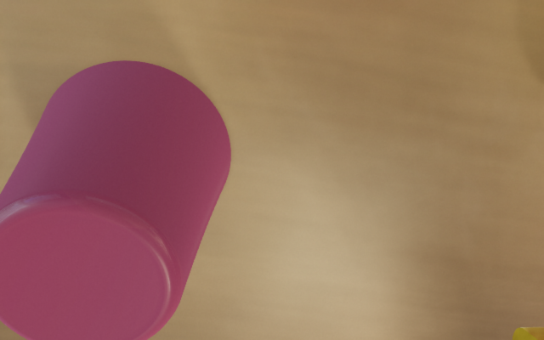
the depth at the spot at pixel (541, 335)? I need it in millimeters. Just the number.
86

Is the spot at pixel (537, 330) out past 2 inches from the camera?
yes

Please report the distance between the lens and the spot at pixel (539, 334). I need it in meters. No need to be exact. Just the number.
0.09

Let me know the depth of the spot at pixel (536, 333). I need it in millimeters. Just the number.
87

